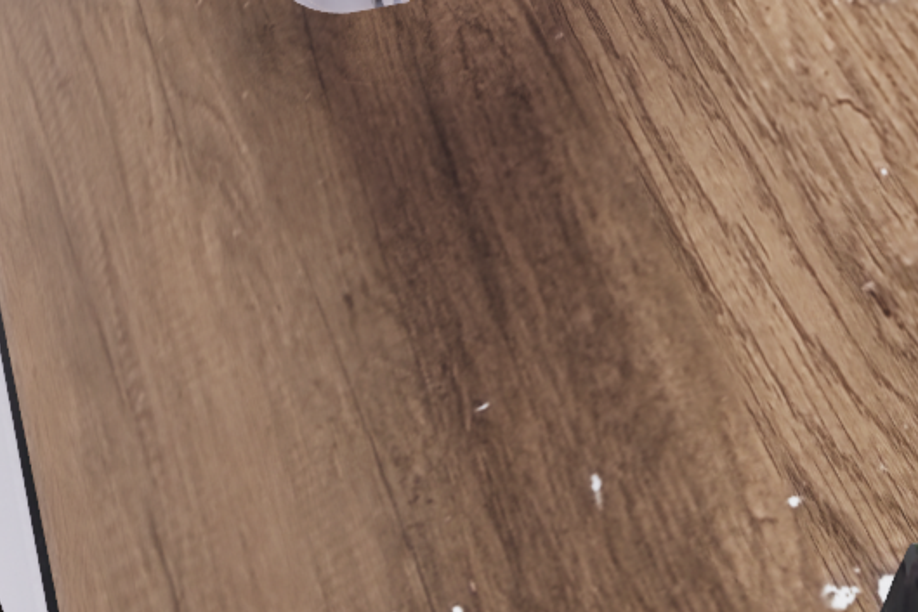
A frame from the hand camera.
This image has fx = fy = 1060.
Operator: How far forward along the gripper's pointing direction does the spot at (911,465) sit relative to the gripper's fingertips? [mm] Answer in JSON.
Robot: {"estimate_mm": 108}
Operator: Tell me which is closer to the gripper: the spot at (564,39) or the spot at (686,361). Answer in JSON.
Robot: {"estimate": "spot at (686,361)"}
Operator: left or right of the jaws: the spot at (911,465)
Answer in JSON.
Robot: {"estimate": "right"}
